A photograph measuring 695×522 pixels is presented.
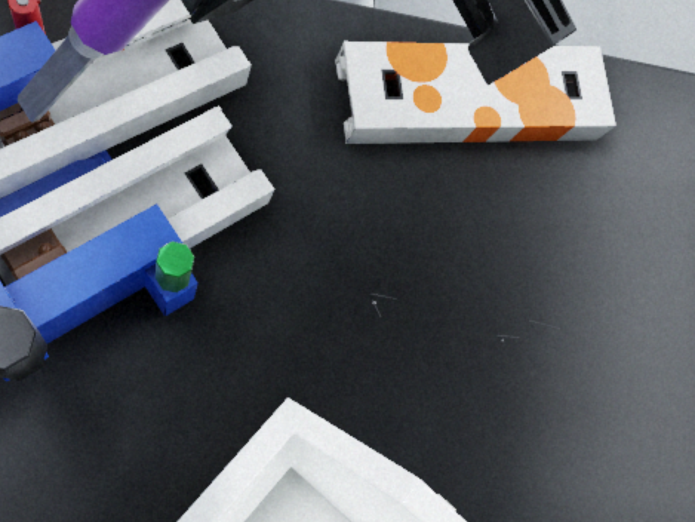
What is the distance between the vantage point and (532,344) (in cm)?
40.6

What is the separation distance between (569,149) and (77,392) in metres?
0.292

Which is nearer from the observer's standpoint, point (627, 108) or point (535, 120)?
point (535, 120)

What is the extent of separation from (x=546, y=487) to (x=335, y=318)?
0.137 meters

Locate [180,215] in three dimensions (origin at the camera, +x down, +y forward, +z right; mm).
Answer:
(-20, 349, -75)

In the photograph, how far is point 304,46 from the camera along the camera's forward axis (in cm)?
41.7

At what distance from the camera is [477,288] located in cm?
40.6

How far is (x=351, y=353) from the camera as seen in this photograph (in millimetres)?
381

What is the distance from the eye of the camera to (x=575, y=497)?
1.279 ft

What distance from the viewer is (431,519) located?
0.258 m

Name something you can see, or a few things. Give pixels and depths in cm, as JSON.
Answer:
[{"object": "green cylinder", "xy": [169, 266], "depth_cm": 30.3}, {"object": "white orange-spotted panel", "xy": [528, 107], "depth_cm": 41.7}]

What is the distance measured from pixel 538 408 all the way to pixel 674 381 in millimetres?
84

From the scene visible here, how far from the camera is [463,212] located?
415 mm

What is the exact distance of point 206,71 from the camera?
1.215 ft

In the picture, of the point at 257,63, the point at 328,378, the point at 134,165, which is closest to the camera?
the point at 134,165

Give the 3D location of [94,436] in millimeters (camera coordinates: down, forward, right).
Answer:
(78, 342, -113)

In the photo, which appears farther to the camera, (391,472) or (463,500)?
(463,500)

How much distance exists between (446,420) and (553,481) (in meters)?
0.064
